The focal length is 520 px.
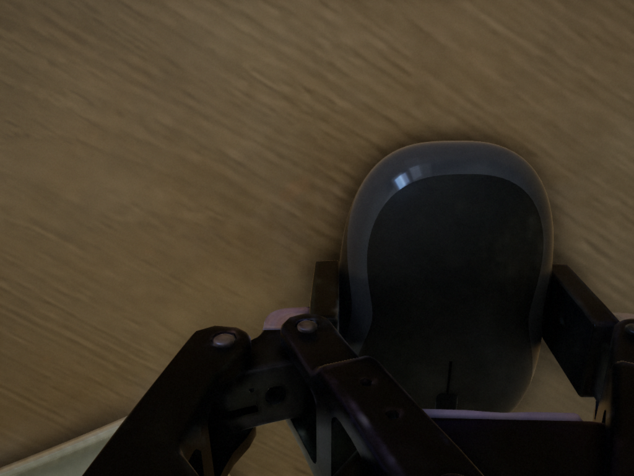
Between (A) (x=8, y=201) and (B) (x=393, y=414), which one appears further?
(A) (x=8, y=201)

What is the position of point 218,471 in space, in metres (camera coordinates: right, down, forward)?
(-0.020, 0.049, 0.108)

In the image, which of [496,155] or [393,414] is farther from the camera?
[496,155]

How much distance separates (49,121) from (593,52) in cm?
15.8

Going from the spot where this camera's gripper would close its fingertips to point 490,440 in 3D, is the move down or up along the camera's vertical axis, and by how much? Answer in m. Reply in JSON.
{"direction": "down", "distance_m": 0.020}

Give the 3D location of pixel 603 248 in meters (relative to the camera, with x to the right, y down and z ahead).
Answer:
(0.090, 0.003, 0.163)

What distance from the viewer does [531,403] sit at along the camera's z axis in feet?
0.61

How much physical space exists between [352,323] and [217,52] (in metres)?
0.09

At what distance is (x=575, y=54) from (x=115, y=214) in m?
0.14

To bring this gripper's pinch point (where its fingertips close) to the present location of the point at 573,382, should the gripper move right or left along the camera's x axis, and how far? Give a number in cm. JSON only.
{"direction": "right", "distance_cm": 2.9}

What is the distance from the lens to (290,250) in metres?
0.17

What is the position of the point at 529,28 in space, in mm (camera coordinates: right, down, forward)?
(57, -57, 141)

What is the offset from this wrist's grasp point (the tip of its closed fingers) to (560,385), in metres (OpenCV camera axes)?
(0.047, 0.038, 0.014)

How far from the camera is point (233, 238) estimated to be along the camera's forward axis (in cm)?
16.8

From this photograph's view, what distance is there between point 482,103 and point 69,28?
11.9cm

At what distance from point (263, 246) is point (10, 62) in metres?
0.09

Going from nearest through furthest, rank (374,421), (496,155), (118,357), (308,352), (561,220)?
(374,421)
(308,352)
(496,155)
(561,220)
(118,357)

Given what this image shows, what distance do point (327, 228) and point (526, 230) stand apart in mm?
61

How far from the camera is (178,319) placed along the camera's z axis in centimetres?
18.1

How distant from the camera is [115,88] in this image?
0.501 ft

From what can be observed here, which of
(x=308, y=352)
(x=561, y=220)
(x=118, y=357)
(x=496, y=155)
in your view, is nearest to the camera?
(x=308, y=352)

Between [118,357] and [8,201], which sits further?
[118,357]

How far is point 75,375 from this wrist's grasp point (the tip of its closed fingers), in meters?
0.14

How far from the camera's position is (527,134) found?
0.15 m

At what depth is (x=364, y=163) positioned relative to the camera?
157 mm

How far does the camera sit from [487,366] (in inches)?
5.50

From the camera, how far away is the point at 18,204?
6.62 inches
